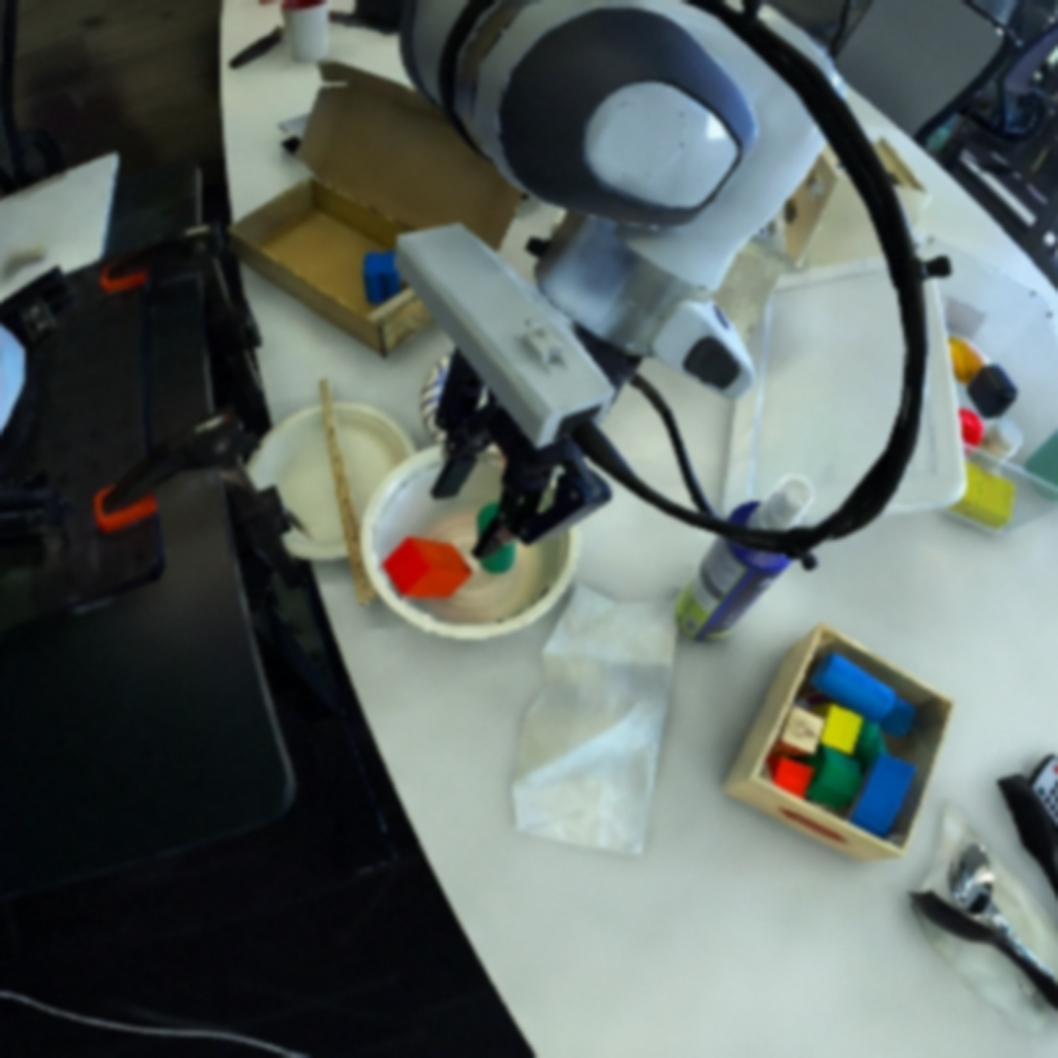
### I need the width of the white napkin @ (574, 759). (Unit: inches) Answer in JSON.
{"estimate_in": 3.7}

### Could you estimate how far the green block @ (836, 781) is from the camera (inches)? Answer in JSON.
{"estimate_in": 17.4}

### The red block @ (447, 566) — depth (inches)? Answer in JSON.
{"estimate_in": 18.3}

